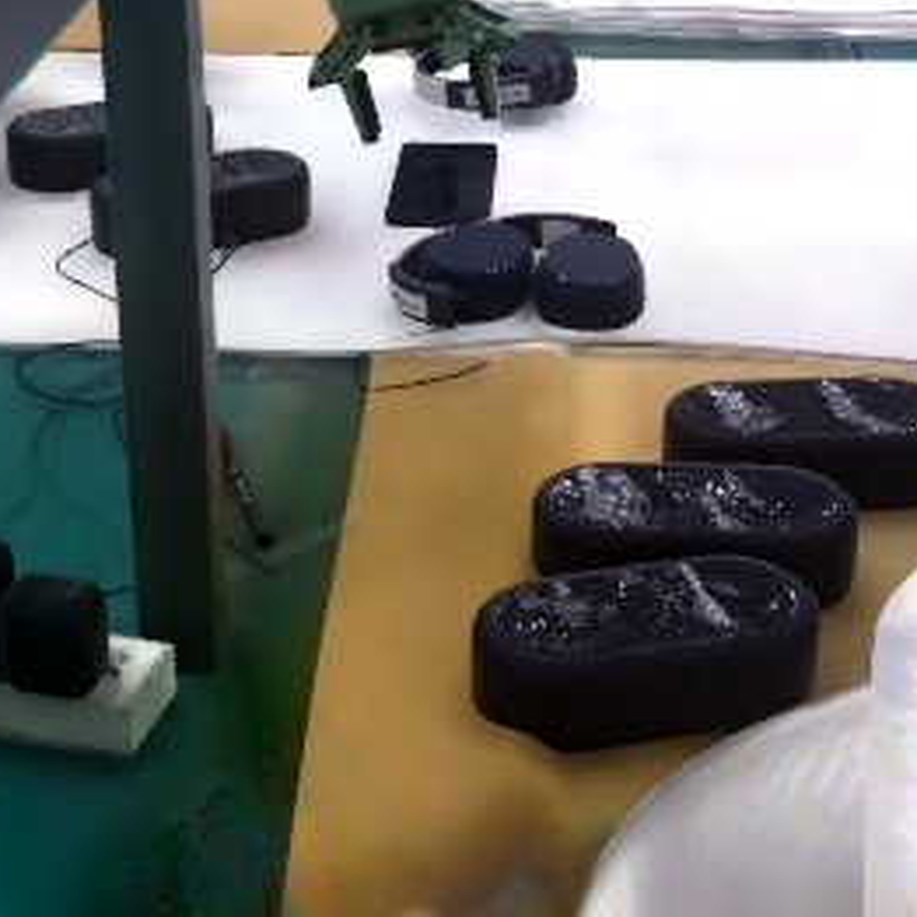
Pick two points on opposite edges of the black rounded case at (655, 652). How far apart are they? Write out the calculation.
Actual size ≈ 16.5 cm
Opposite edges: (469, 678), (818, 630)
Size in pixels = √((818 − 469)² + (678 − 630)²) = 352 px
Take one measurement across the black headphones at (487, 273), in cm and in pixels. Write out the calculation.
Actual size ≈ 17.1 cm
Opposite edges: (388, 273), (644, 273)
Size in pixels = 644 − 388 = 256 px
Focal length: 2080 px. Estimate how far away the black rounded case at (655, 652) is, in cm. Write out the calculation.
Depth = focal length × actual size ÷ size in pixels = 2080 × 16.5 ÷ 352 = 97.5 cm
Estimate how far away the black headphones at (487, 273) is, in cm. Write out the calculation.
Depth = focal length × actual size ÷ size in pixels = 2080 × 17.1 ÷ 256 = 138.9 cm
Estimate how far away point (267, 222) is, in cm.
152.4
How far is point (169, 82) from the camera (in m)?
0.910
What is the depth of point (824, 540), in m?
1.045
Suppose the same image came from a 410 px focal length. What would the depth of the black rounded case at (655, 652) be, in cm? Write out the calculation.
Depth = focal length × actual size ÷ size in pixels = 410 × 16.5 ÷ 352 = 19.2 cm
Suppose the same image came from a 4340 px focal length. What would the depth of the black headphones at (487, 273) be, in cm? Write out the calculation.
Depth = focal length × actual size ÷ size in pixels = 4340 × 17.1 ÷ 256 = 289.9 cm
